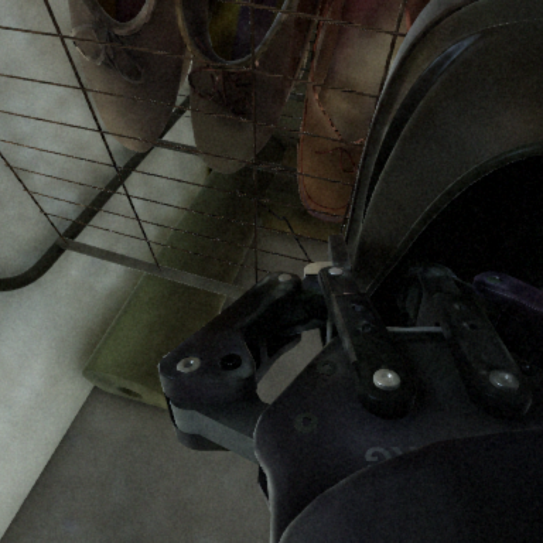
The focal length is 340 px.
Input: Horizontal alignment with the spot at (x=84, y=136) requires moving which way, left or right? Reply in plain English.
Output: The spot at (x=84, y=136) is positioned to the gripper's left.
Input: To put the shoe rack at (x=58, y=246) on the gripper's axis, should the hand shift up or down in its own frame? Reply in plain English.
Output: In the tool frame, pointing straight at the shoe rack at (x=58, y=246) requires the gripper to move down.
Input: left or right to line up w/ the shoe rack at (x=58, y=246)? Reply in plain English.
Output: Relative to the end effector, the shoe rack at (x=58, y=246) falls on the left.
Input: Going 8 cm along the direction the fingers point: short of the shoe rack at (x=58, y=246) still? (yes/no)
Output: yes
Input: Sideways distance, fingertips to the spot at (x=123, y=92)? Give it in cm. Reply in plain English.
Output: The left/right displacement of the spot at (x=123, y=92) relative to the tool tip is 21.1 cm to the left.
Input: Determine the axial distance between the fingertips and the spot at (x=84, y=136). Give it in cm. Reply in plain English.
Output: In the pointing direction, the distance still to close between the jaws and the spot at (x=84, y=136) is 25.8 cm.
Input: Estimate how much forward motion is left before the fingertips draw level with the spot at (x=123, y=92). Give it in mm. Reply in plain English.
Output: The fingertips would draw level with the spot at (x=123, y=92) after a forward move of 225 mm.
